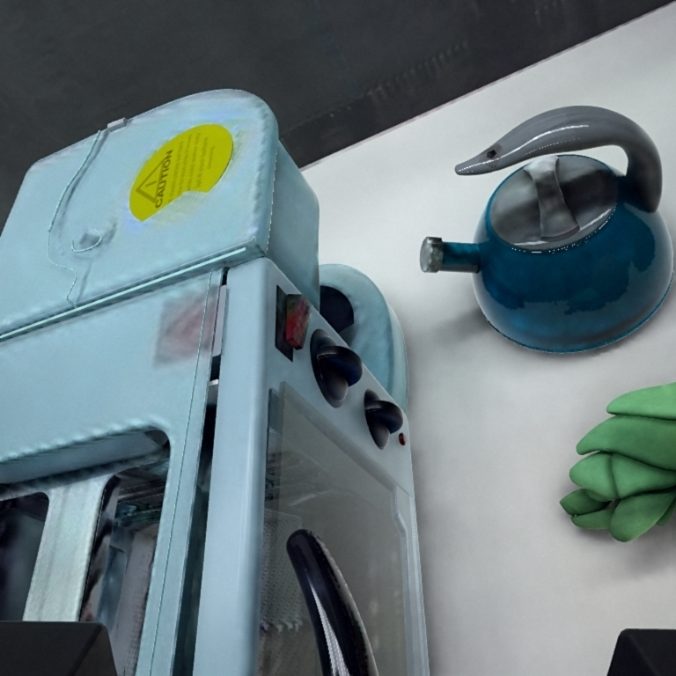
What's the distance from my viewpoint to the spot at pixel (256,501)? Approximately 20.2 centimetres.
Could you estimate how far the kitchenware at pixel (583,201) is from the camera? Approximately 35.4 centimetres.
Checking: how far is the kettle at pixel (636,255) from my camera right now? Approximately 35.3 centimetres.
